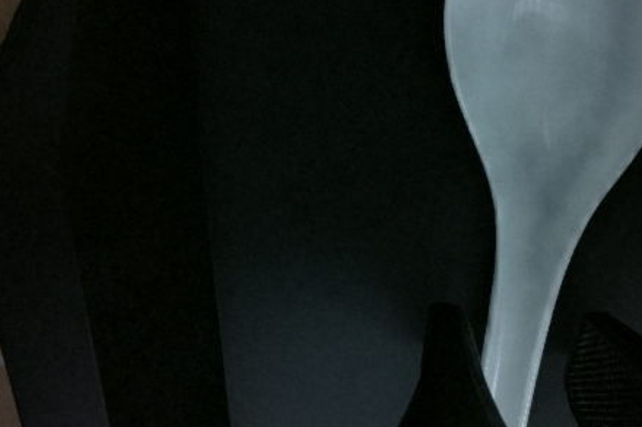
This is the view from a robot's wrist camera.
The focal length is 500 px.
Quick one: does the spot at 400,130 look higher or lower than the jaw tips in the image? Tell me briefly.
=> In the image, the spot at 400,130 appears higher than the jaw tips.
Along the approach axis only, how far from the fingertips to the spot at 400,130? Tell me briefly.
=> 0.011 m in the pointing direction.
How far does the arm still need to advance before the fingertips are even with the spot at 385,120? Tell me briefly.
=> The spot at 385,120: 0.011 m.
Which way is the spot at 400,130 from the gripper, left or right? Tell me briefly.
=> I'd say left.
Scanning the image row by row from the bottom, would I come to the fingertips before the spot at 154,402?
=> No.
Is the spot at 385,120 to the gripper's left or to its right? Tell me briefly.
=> I'd say left.
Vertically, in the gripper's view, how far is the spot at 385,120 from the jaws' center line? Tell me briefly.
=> That's 0.051 m up, gripper frame.
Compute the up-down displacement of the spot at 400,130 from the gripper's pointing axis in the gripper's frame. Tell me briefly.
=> 0.048 m up in the tool frame.
